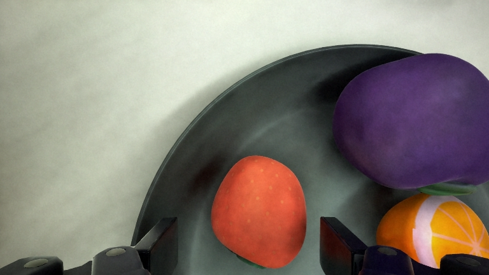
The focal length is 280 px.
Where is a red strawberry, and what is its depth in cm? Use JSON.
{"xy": [244, 221], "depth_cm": 12.0}
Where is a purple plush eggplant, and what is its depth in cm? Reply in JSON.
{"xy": [391, 121], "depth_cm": 12.2}
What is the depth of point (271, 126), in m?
0.172
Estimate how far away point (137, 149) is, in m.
0.171
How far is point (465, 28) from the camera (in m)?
0.205
